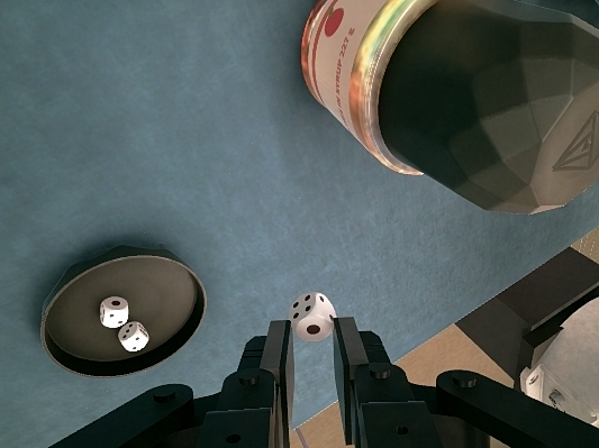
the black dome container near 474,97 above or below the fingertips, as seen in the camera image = above
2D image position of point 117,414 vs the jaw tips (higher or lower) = lower
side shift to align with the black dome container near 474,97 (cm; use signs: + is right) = 5.2
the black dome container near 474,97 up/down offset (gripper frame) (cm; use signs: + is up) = 8.1
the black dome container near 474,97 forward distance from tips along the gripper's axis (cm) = 1.3
